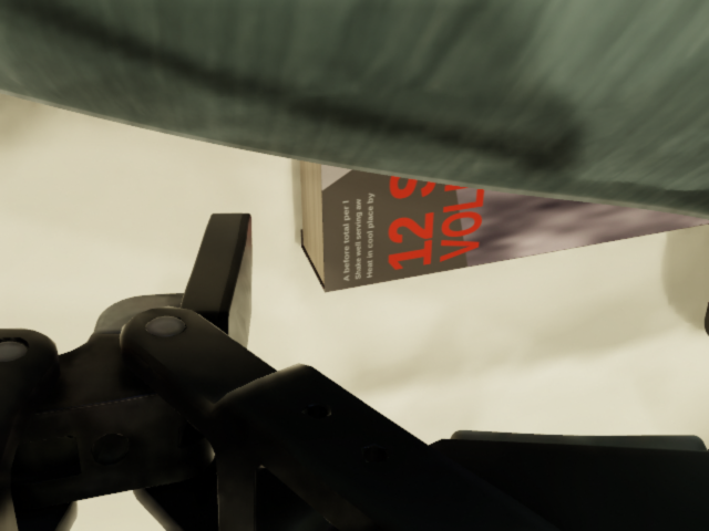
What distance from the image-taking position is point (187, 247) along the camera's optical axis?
0.247 meters

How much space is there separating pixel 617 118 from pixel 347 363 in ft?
0.670

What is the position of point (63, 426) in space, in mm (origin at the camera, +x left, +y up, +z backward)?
(36, -20, -104)

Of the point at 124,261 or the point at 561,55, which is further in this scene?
the point at 124,261

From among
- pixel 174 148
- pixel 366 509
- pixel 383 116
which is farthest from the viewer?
pixel 174 148

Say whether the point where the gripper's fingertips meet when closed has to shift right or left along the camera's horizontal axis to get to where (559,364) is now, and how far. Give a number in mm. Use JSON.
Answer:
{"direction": "right", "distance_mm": 55}

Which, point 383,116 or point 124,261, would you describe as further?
point 124,261

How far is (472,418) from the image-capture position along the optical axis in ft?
1.093

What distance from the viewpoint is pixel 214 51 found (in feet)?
0.286

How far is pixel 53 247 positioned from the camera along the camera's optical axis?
0.773ft

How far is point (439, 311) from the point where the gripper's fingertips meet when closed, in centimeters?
12.4

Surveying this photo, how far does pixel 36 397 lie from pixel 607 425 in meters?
0.305

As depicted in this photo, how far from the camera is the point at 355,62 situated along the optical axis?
0.281 feet

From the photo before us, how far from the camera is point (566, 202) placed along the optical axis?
0.244m

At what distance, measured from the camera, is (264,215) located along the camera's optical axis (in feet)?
0.812

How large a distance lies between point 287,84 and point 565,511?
0.053 meters

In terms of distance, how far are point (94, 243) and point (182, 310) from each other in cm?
13.5

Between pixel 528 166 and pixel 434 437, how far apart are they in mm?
235

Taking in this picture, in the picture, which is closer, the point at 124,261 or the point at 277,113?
the point at 277,113

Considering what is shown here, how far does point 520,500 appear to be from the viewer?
8.7 cm

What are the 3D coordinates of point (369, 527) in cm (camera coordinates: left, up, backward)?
(-0.1, -2.4, -7.7)

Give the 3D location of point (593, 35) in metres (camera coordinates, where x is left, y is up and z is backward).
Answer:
(-0.023, 0.022, -0.081)

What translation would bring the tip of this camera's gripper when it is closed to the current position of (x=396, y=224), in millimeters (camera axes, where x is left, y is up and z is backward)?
(13, 6, -61)

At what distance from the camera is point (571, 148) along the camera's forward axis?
10.7cm

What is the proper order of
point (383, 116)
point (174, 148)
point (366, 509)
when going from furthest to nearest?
point (174, 148) → point (383, 116) → point (366, 509)

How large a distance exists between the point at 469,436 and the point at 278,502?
2.3cm

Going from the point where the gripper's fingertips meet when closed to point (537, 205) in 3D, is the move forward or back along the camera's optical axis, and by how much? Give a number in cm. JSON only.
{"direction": "forward", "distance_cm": 7.2}
